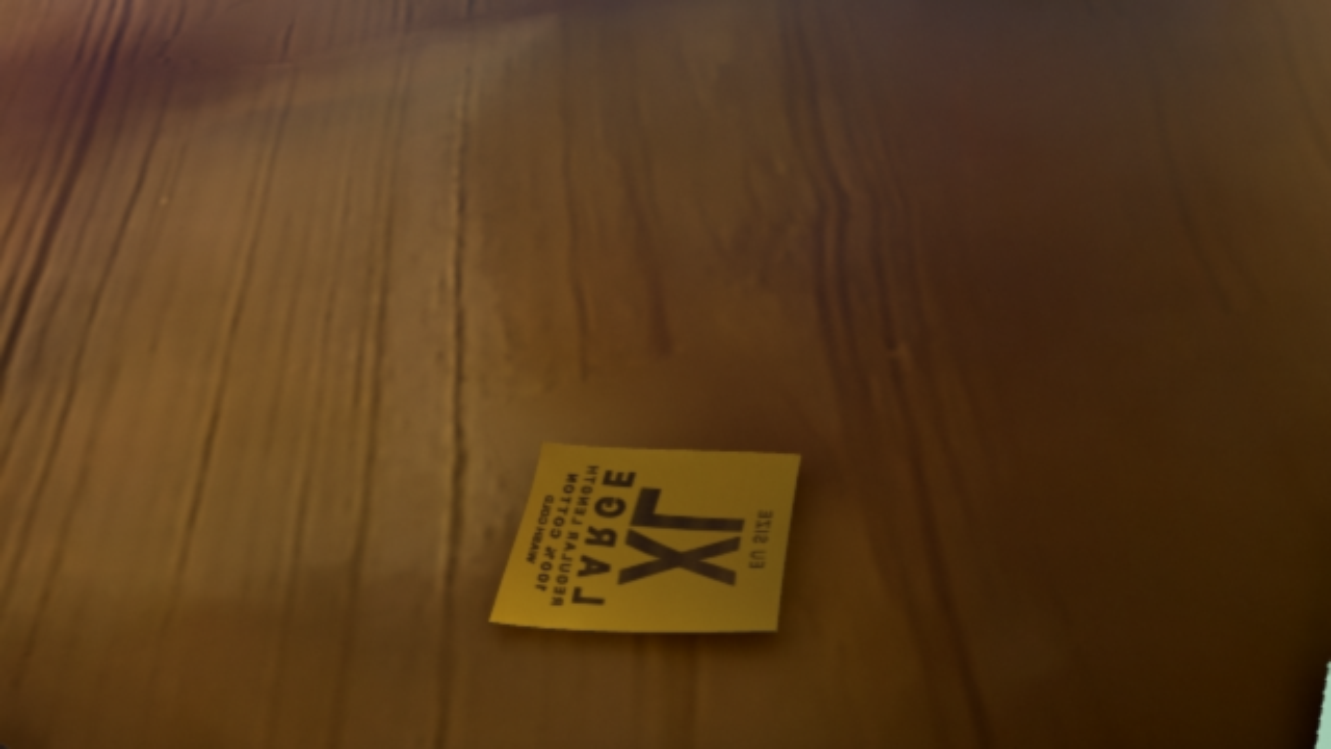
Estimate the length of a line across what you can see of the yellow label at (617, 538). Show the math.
Physical size ≈ 3.7 cm
Opposite edges: (518, 534), (785, 547)
Size in the image = √((785 - 518)² + (547 - 534)²) = 267 px
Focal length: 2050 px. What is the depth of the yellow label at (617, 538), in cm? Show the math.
Distance = focal length × physical size / size in the image = 2050 × 3.7 / 267 = 28.4 cm
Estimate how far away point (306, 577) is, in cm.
28.3
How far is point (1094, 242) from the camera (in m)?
0.343
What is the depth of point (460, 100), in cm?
39.4
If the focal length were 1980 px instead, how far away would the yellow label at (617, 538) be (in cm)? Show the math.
Distance = focal length × physical size / size in the image = 1980 × 3.7 / 267 = 27.4 cm
